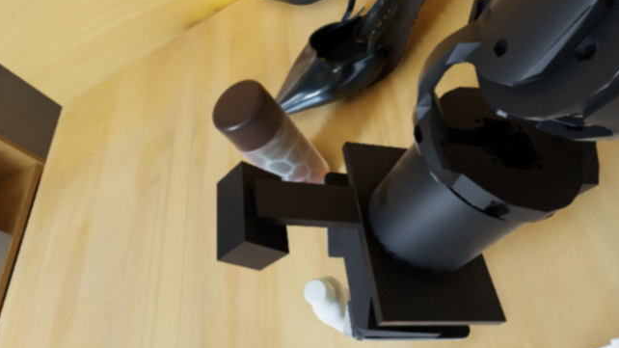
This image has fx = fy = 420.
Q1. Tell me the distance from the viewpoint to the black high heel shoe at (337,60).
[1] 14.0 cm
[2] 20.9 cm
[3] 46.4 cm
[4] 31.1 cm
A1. [3]

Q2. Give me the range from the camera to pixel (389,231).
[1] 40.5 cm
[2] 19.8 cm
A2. [2]

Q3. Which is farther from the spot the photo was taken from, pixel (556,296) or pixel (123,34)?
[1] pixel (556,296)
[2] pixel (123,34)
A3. [2]

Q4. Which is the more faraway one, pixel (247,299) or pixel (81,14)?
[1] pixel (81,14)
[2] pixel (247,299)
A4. [1]

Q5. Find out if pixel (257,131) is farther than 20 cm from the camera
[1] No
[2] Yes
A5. [2]

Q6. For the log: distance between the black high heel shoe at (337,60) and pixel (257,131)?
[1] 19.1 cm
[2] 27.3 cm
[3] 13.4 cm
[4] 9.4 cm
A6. [1]

